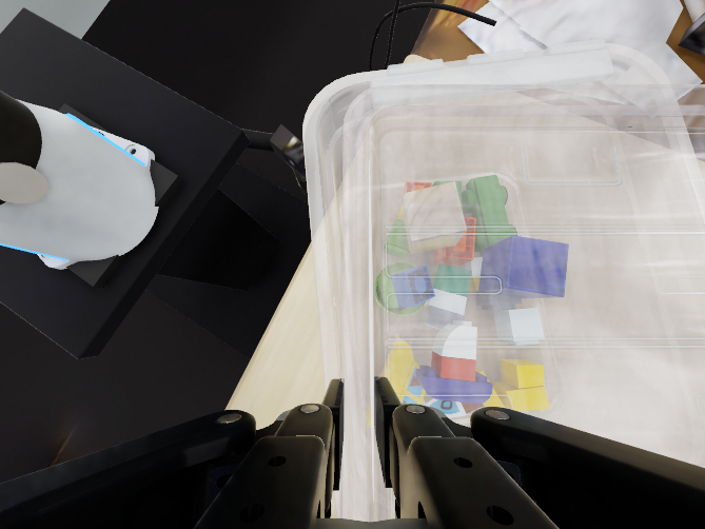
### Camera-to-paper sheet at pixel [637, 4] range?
0.398 m

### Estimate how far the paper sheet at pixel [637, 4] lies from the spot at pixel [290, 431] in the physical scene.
0.712 m

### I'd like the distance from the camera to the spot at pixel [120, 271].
0.306 m

